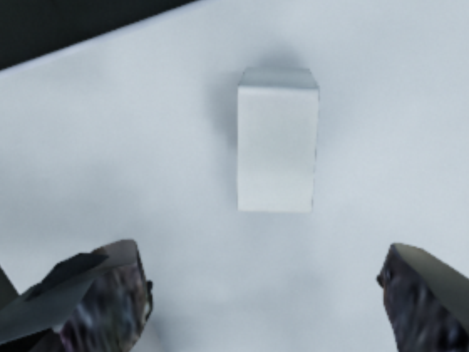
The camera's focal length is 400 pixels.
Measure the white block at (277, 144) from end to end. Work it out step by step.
Actual span ≈ 4.4 cm
Edge pixels: (276, 212), (279, 67)
Apparent span = √((279 - 276)² + (212 - 67)²) = 145 px
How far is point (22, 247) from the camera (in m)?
0.16
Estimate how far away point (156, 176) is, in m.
0.15
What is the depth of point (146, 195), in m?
0.15
